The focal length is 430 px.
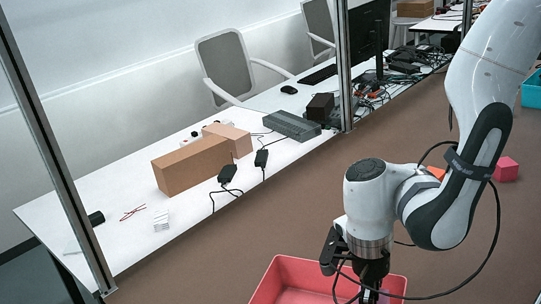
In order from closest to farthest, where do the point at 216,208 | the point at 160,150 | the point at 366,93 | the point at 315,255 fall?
the point at 315,255 → the point at 216,208 → the point at 160,150 → the point at 366,93

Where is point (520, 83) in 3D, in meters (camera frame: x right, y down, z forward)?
(0.382, -0.105, 0.664)

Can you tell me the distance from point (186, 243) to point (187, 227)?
0.10 metres

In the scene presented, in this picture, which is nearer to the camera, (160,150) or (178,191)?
(178,191)

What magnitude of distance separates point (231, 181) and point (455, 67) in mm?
1113

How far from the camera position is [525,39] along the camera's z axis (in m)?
0.63

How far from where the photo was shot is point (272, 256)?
4.099 ft

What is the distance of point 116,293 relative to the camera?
3.926 ft

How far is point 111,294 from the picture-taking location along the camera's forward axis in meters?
1.20

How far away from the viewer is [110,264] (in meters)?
1.33

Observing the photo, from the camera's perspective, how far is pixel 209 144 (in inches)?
66.95

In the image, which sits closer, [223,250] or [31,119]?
[31,119]

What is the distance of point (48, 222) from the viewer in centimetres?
159.7

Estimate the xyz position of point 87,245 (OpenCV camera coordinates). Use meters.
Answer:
(-0.489, 0.250, 1.132)

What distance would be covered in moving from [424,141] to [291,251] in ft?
2.64

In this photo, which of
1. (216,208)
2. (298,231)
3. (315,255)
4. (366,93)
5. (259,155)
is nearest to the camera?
(315,255)

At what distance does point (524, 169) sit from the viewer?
1.47 meters

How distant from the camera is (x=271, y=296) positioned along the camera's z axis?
3.495 feet

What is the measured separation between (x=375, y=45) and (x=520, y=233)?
56.20 inches

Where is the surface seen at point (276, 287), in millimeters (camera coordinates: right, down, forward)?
(16, 348, 1096)

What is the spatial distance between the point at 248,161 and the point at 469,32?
1220mm

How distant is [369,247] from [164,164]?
3.301ft
